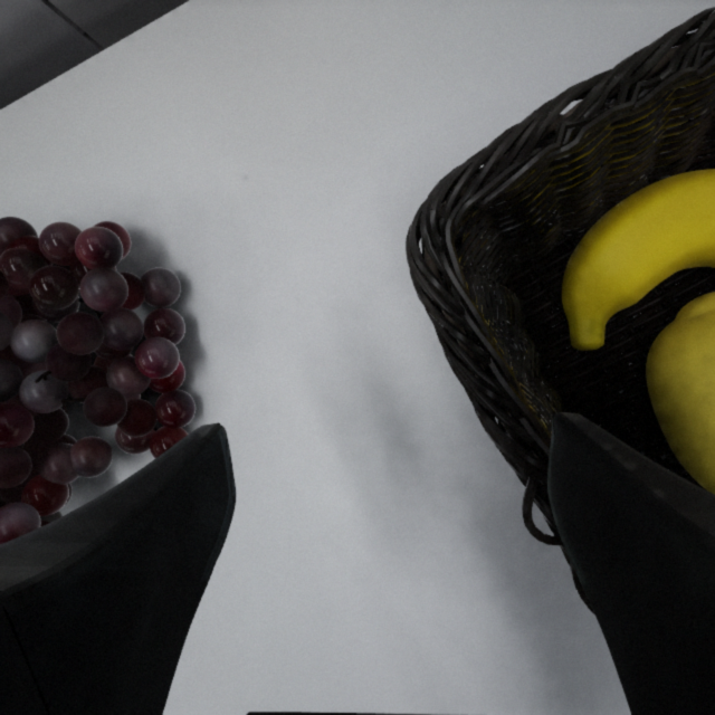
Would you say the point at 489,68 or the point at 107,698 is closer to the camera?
the point at 107,698

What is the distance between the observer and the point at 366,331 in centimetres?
25.7

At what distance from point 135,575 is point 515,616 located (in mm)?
222

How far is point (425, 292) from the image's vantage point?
163 mm

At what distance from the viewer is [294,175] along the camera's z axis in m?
0.259

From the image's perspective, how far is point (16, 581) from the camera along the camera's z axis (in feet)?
0.199

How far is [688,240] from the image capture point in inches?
7.35

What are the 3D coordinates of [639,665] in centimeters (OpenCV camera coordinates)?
(4.4, 4.8, 8.4)

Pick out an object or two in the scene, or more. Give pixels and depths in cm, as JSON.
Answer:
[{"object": "yellow banana", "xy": [647, 248], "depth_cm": 18.9}]

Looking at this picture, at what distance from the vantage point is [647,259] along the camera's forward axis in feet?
0.623

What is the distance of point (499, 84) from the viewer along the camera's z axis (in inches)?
9.58

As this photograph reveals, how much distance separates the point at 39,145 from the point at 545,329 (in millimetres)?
266

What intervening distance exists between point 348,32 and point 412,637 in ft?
0.948

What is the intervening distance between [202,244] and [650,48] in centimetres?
19.9

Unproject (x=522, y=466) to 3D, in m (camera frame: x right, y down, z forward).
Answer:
(0.048, 0.031, 0.156)

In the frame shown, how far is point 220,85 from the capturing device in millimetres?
262

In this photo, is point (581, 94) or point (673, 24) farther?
point (673, 24)

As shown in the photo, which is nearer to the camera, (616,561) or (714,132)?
(616,561)
